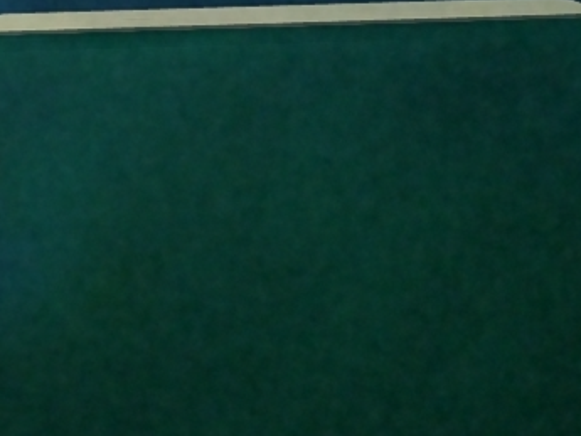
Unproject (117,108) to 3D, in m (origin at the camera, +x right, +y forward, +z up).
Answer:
(-0.017, 0.120, 0.010)

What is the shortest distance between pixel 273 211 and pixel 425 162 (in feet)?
0.050

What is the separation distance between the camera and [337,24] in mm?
121

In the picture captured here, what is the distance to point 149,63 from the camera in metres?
0.119

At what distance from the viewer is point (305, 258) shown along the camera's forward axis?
0.407ft

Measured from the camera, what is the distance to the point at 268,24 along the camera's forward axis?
123 mm

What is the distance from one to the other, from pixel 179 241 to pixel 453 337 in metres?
0.029

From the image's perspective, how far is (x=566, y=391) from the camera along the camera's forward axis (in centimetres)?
12.8

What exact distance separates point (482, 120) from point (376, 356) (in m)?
0.026

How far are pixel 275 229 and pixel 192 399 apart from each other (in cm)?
1.9

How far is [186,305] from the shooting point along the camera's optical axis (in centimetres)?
12.5

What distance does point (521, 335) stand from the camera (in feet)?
0.414

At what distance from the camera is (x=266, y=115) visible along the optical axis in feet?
0.395

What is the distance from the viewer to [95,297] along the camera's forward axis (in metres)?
0.125

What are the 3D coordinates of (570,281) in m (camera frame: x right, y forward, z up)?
(0.027, 0.125, -0.006)

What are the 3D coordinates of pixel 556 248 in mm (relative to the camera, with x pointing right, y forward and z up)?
(26, 124, -3)

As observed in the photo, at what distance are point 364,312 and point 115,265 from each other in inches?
0.98
